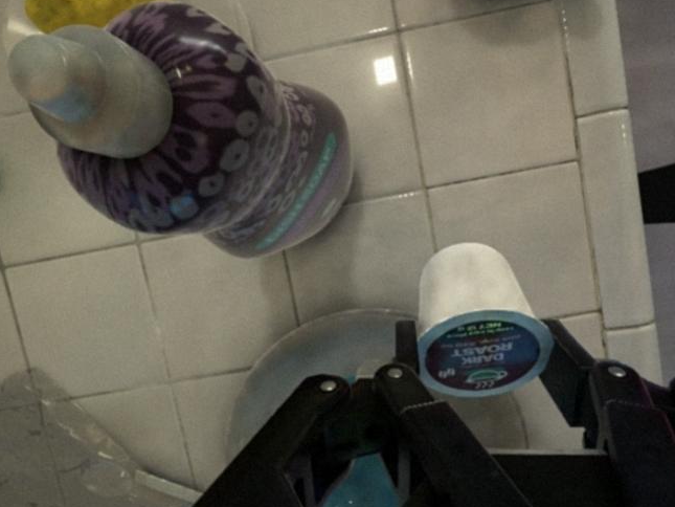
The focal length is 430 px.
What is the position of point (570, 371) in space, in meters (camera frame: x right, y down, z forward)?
(0.072, 0.037, 0.124)

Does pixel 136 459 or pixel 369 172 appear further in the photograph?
pixel 136 459

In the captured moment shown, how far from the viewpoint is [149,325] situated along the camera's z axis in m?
0.351

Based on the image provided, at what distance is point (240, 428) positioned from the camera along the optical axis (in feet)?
1.037

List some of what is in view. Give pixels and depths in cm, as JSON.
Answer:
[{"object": "white spoon", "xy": [190, 498], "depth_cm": 33.7}, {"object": "coffee pod", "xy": [464, 342], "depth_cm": 13.8}, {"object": "purple soap bottle", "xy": [228, 136], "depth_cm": 12.1}]

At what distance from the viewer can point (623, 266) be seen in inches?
11.45

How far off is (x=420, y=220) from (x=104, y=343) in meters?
0.266

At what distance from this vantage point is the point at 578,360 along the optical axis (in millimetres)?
121

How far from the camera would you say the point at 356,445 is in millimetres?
113

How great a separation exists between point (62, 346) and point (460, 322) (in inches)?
13.70

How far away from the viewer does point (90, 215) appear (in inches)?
13.93

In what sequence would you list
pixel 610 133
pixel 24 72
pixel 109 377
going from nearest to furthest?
1. pixel 24 72
2. pixel 610 133
3. pixel 109 377

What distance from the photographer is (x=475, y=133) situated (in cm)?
30.6

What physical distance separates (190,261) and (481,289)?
258 mm

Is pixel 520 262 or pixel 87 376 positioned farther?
pixel 87 376

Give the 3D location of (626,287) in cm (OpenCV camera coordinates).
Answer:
(21.2, 2.5, 29.1)

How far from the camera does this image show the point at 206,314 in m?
0.343

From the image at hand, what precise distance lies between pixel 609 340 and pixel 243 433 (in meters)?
0.280
